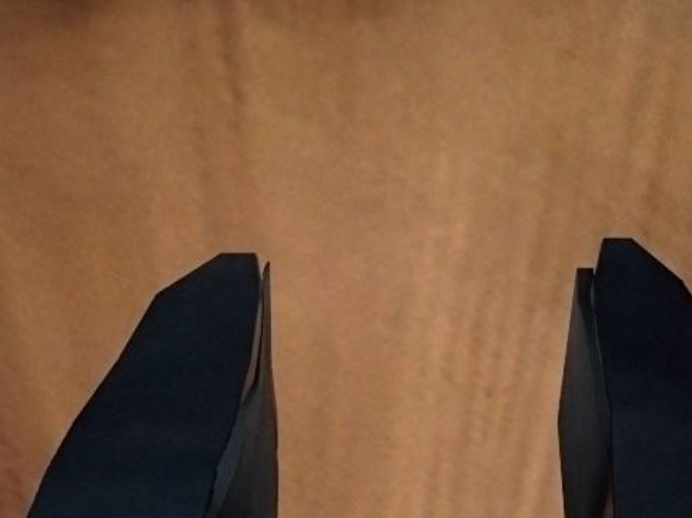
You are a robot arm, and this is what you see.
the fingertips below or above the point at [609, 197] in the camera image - below
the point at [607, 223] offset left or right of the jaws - 3.9 cm right
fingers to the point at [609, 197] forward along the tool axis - 7.7 cm
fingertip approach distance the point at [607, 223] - 7.5 cm
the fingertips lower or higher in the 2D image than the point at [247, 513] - higher
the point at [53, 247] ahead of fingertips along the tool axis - 7.4 cm
